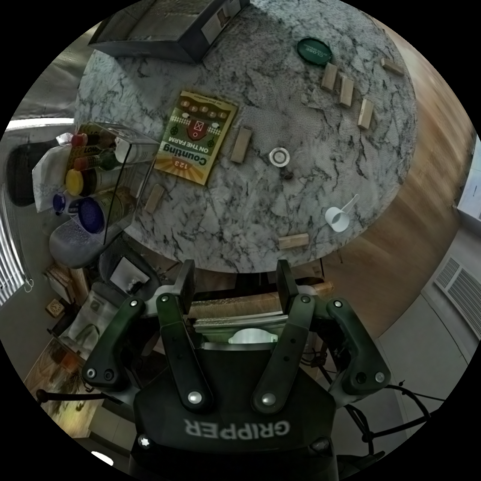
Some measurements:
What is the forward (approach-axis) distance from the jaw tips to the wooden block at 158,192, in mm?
285 millimeters

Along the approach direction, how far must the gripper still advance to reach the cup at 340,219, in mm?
255 millimeters

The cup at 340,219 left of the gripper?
no

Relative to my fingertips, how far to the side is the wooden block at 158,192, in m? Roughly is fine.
0.19 meters left

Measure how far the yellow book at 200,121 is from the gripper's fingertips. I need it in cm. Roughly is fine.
34 centimeters

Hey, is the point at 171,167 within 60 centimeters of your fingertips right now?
yes

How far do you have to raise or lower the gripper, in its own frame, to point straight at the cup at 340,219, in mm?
62 millimeters down

